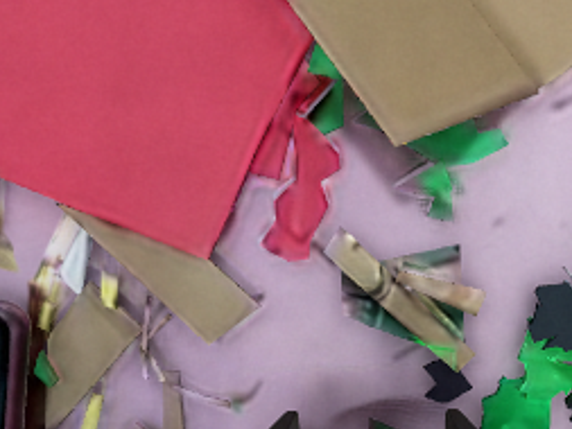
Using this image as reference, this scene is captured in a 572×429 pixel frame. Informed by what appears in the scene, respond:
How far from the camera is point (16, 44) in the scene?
0.199 metres

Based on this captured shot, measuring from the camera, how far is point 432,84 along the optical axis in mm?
149

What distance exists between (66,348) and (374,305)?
0.141m

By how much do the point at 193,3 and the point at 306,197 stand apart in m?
0.089

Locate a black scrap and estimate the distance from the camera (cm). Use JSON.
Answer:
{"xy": [448, 380], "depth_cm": 16.3}

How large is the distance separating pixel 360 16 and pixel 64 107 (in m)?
0.125

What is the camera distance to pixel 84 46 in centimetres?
19.4

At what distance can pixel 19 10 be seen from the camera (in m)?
0.200

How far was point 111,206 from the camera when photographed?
190 mm

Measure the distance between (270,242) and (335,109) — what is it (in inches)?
2.53

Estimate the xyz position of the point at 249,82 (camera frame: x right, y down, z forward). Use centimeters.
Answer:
(-1.1, -5.3, 18.1)

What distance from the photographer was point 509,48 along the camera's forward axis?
0.517 ft

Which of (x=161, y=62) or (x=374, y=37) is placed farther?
(x=161, y=62)

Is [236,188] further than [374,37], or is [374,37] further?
[236,188]

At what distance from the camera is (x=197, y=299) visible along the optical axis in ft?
0.606

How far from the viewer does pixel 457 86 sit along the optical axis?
150mm

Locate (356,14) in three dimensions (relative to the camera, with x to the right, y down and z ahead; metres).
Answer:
(0.029, -0.071, 0.153)
